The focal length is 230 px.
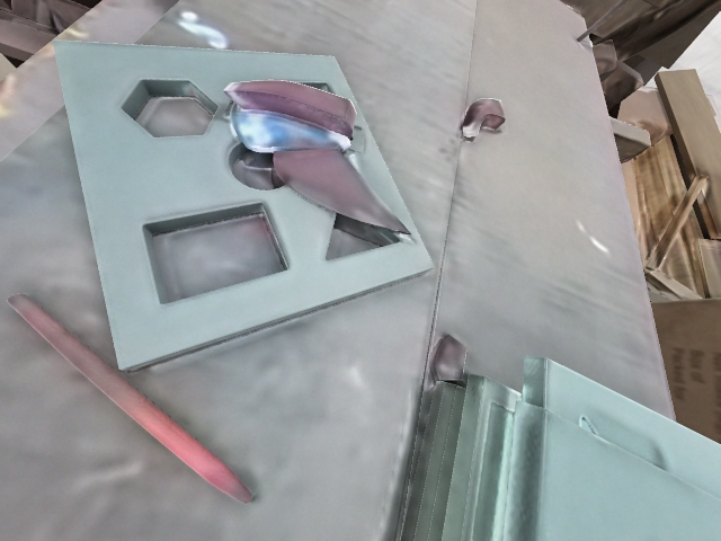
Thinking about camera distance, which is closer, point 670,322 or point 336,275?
point 336,275

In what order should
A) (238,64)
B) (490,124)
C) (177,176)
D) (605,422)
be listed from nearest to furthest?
(605,422), (177,176), (238,64), (490,124)

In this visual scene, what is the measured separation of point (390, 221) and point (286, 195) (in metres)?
0.047

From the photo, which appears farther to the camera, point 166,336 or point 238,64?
point 238,64

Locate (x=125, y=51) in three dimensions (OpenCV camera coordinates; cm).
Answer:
(-10.1, -9.4, 10.1)

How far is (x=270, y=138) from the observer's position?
0.104 m

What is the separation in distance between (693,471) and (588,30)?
1.352 ft

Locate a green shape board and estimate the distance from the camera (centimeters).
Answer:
(192,175), 9.3 centimeters

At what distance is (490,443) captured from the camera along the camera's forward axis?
6.5 centimetres

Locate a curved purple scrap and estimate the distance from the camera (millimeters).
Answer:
(259, 126), 103 millimeters

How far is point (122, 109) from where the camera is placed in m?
0.093

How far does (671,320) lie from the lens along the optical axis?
0.491 metres

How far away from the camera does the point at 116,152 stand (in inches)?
3.45

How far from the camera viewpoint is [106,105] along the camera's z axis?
0.301ft

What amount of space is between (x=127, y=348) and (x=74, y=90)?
0.102m

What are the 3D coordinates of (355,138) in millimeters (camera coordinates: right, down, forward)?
(-3, -69, 123)

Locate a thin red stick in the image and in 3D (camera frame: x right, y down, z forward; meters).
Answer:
(96,374), at (-0.080, 0.031, 0.071)

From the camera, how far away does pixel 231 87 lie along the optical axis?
99mm

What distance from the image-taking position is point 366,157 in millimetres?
121

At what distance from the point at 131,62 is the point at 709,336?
2.798ft

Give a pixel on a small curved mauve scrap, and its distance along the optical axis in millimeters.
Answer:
[482,108], 162 millimeters
